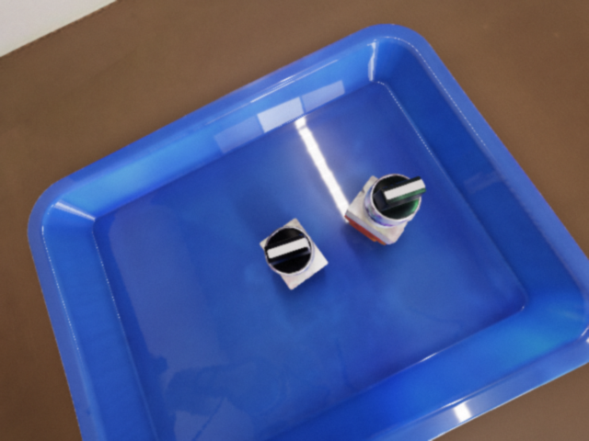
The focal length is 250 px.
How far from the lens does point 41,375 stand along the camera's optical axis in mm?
204

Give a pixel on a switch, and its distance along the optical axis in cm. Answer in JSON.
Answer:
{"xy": [287, 243], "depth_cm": 12.7}

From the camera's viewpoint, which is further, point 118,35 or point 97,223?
point 118,35

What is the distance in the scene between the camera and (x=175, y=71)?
245mm

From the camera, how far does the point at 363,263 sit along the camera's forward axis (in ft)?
0.64

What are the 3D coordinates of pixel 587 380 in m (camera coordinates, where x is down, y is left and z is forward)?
(0.108, -0.197, 0.171)

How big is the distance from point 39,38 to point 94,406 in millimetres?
357

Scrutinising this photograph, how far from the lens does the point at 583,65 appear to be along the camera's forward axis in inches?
8.27

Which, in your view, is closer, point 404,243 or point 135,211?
point 404,243

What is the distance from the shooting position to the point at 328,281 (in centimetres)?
19.5

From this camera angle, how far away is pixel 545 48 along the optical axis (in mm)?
216

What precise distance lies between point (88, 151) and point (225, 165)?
0.13 metres

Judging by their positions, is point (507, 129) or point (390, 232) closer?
point (390, 232)

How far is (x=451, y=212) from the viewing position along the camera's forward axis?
0.644ft

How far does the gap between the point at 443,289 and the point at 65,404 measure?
0.988 ft

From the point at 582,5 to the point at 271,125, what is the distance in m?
0.29

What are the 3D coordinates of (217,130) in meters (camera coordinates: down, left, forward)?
(-0.072, 0.062, 0.204)

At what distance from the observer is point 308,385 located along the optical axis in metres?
0.18
